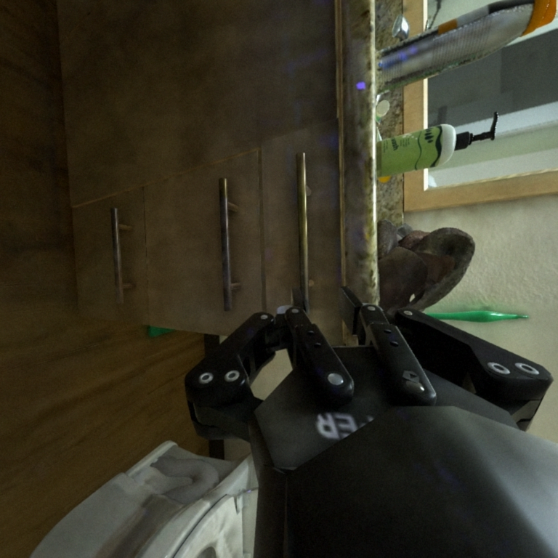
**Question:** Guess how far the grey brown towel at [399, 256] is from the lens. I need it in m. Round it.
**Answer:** 0.33

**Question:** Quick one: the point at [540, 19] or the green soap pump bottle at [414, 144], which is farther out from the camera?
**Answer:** green soap pump bottle at [414, 144]

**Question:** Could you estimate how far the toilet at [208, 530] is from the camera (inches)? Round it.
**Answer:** 22

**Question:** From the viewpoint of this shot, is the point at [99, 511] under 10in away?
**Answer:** No

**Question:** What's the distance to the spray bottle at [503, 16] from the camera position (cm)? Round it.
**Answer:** 25

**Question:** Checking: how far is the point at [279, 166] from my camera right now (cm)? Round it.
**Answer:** 30

